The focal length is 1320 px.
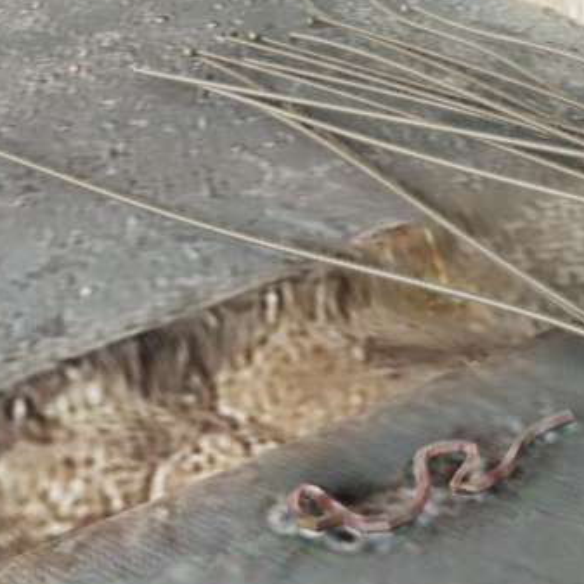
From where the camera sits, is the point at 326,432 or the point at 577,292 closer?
the point at 326,432

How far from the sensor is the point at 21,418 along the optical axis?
0.934 feet

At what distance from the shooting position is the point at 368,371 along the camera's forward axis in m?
0.297

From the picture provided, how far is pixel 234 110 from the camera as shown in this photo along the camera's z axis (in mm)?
399

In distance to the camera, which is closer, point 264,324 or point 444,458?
point 444,458

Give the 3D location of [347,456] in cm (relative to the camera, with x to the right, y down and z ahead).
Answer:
(1.1, 3.3, 26.1)

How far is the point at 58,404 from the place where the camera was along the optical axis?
289 millimetres

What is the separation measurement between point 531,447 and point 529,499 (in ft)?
0.049

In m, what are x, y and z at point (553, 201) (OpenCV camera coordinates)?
(0.068, -0.023, 0.346)

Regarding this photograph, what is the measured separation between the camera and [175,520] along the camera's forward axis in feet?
0.817

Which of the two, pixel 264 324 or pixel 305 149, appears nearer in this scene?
pixel 264 324

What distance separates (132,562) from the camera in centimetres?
24.0

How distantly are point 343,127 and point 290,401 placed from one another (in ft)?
0.376

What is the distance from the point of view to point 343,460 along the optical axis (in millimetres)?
260

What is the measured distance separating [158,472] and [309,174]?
0.380 feet

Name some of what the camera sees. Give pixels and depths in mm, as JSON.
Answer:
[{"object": "thin spoke", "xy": [574, 174], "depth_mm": 343}]

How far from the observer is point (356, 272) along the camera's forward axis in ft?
1.055

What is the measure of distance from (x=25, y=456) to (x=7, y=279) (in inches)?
2.52
